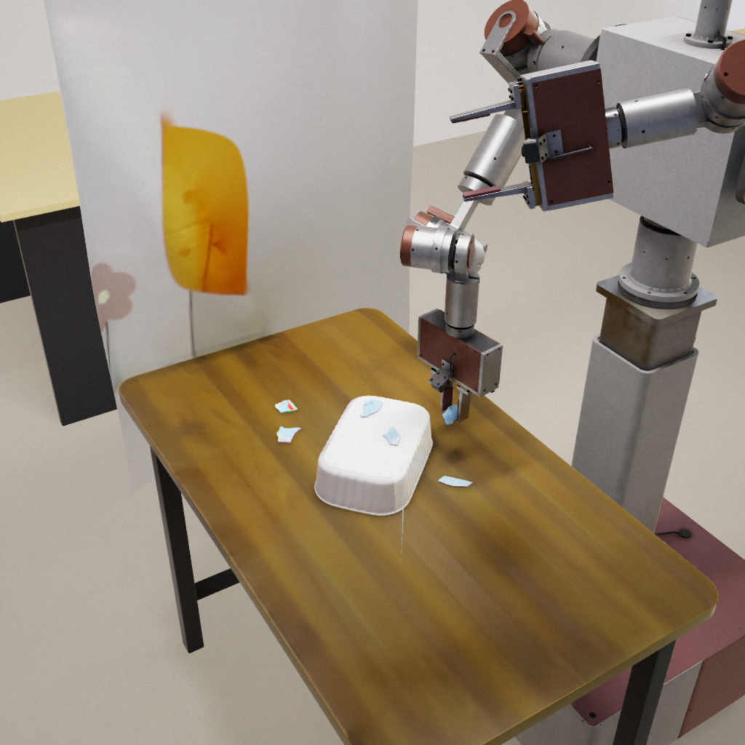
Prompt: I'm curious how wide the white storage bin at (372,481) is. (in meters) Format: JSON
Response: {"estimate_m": 0.17}

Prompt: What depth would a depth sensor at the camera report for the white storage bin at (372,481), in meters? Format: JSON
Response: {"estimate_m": 1.46}

